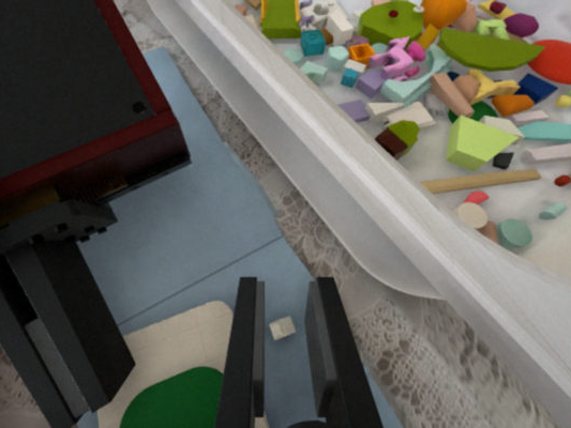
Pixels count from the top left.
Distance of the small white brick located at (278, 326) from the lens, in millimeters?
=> The small white brick located at (278, 326) sits 124 mm from the camera.
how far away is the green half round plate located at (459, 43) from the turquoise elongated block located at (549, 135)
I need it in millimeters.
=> Between the turquoise elongated block located at (549, 135) and the green half round plate located at (459, 43), the distance is 88 mm.
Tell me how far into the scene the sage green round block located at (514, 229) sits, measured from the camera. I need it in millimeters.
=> Measured from the camera, the sage green round block located at (514, 229) is 153 mm away.
